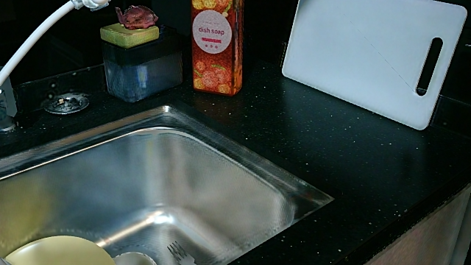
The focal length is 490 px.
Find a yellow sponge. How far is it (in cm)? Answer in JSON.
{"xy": [129, 40], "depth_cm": 84.0}
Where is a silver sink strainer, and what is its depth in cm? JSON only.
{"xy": [58, 106], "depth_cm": 88.9}
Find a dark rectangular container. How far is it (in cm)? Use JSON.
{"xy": [161, 73], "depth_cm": 94.2}
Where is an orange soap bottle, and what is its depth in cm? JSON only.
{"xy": [221, 18], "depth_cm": 87.3}
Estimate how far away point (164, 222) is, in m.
0.965
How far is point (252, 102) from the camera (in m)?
0.926
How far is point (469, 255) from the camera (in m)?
0.884
